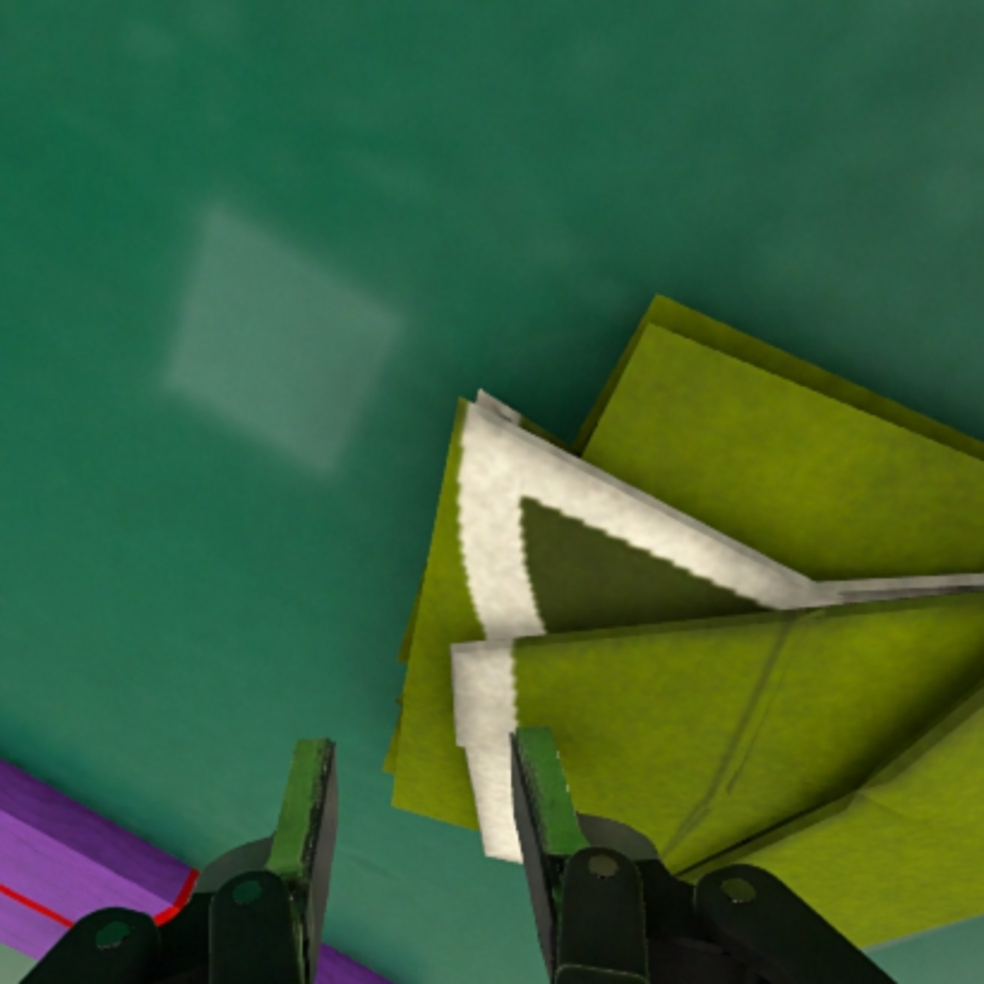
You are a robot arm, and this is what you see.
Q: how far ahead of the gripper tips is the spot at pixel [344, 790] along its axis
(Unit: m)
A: That'd be 0.103 m.
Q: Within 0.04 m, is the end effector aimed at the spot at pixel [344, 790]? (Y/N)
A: N
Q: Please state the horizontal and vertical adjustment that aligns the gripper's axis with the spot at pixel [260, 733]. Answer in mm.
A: It's 60 mm left and 56 mm down.
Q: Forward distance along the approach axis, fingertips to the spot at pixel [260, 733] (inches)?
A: Approx. 4.0 in.
